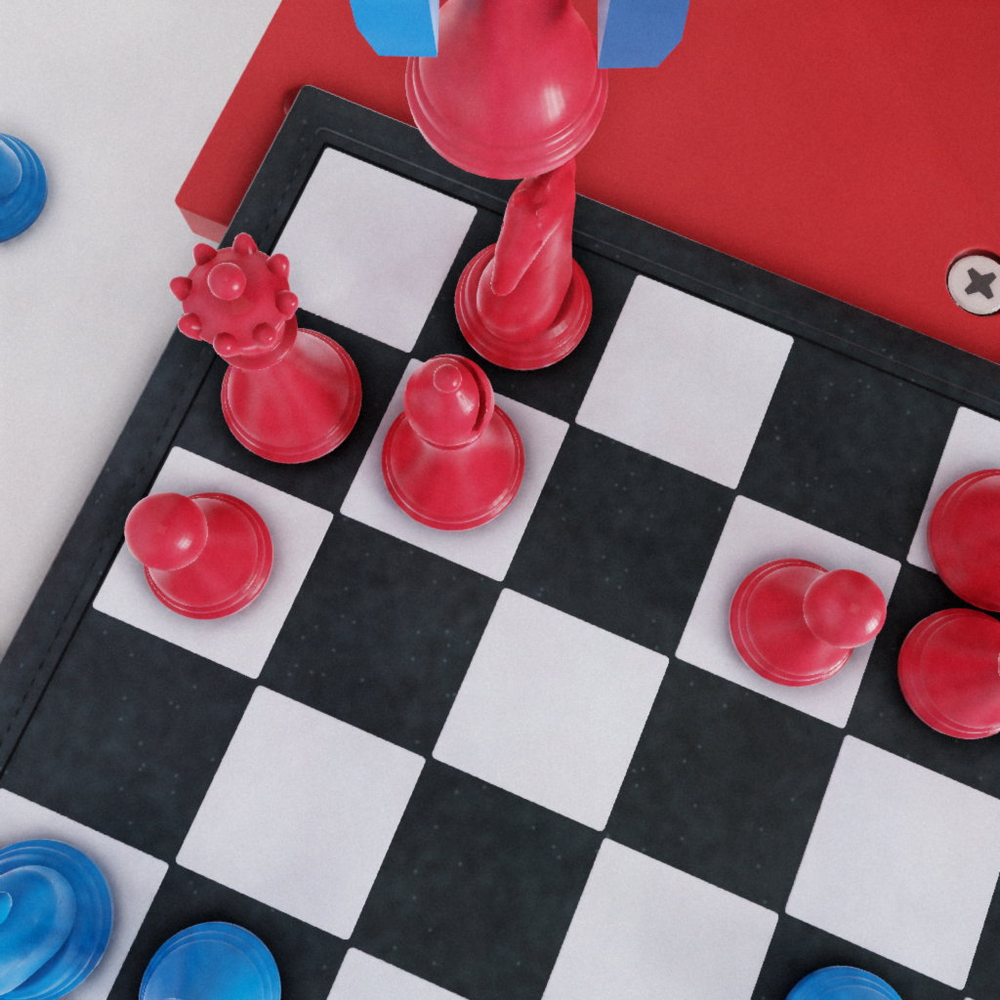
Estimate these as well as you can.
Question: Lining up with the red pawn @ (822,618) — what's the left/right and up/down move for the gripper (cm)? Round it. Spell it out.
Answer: right: four centimetres and down: four centimetres

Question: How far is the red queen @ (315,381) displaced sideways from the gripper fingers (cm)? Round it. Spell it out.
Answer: left: one centimetre

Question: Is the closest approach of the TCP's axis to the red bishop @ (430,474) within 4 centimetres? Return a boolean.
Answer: true

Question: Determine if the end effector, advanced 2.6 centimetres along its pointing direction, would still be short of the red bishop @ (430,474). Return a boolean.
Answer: true

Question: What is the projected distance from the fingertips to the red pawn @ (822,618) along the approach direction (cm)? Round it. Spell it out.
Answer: three centimetres

